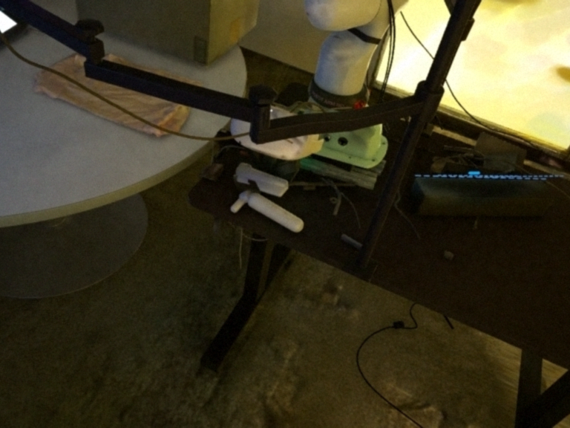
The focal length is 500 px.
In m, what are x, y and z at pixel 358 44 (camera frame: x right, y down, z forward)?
(0.152, -0.351, 1.038)

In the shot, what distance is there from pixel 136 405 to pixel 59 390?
0.234 meters

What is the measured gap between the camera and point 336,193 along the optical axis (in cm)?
116.1

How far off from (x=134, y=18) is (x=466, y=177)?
1054mm

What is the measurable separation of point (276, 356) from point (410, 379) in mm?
457

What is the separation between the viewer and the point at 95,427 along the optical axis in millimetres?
1415

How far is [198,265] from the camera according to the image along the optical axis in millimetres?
1883

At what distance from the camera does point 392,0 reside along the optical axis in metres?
0.980

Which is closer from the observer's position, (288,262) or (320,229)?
(320,229)

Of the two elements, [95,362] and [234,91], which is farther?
[95,362]

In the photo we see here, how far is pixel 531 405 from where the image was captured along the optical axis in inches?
61.16

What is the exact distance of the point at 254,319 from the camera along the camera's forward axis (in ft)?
5.746

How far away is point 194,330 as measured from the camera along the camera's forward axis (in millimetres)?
1685

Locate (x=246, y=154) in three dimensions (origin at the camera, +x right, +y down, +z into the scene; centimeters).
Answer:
(-9.1, -14.2, 118.2)

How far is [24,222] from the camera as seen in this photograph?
1.017 metres

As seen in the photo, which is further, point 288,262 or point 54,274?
point 288,262

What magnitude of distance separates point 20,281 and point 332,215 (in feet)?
3.943
